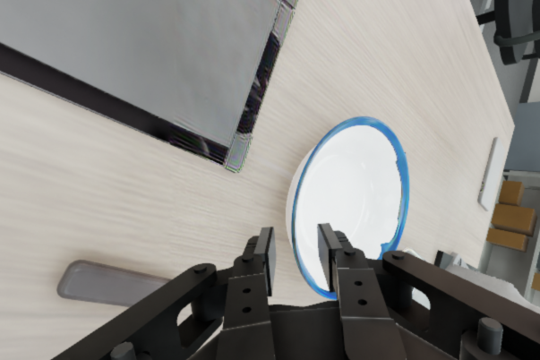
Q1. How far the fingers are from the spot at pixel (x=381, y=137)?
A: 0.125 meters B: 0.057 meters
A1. A

